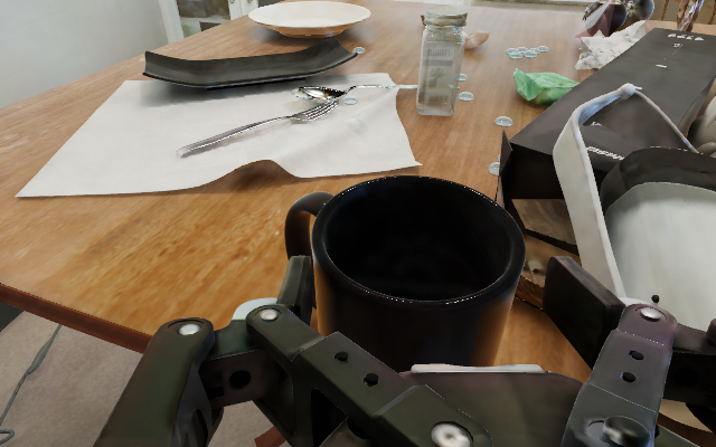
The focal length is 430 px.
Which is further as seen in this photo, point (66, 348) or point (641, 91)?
point (66, 348)

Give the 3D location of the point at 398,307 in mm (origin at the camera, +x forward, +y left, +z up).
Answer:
(136, -13, -27)

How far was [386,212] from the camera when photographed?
0.674 feet

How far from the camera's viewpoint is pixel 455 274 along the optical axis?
216 mm

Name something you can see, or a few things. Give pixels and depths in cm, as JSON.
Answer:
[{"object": "glass jar", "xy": [439, 43], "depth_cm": 44.1}, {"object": "silver fork", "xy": [184, 151], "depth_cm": 40.5}, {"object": "silver spoon", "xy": [307, 94], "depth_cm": 51.5}, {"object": "white plate", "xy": [294, 18], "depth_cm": 83.6}, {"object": "black tray", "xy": [227, 76], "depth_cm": 56.1}]

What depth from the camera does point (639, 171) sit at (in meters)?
0.203

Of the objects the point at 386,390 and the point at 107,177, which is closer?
the point at 386,390

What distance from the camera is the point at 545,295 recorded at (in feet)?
0.516

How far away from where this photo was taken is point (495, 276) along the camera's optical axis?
0.184 meters

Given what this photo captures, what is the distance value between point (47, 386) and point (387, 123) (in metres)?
1.152

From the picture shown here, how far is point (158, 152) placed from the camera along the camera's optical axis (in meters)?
0.413

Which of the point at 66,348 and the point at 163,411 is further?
the point at 66,348

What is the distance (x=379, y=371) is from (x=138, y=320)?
21.7cm

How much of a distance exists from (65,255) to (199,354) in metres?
0.261

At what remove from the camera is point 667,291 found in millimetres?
173

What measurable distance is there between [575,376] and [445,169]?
0.709 ft

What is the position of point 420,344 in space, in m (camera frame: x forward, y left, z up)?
(0.145, -0.021, -0.041)

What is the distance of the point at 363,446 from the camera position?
2.95 inches
